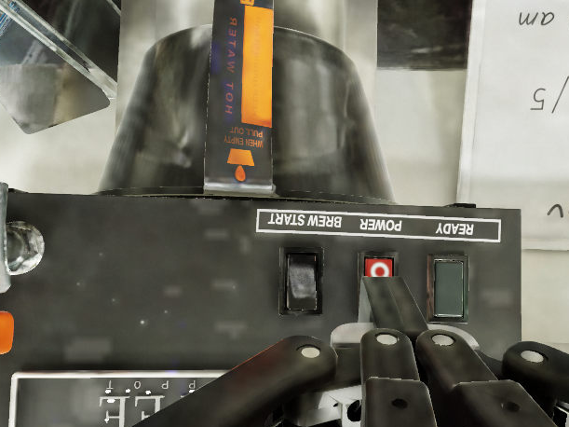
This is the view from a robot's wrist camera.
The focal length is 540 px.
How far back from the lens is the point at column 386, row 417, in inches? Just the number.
3.6
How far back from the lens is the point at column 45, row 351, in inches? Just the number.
7.4
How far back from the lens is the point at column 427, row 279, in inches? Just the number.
7.9
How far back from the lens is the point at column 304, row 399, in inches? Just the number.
4.5
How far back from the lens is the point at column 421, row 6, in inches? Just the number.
28.9
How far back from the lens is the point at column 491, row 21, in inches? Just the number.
25.6
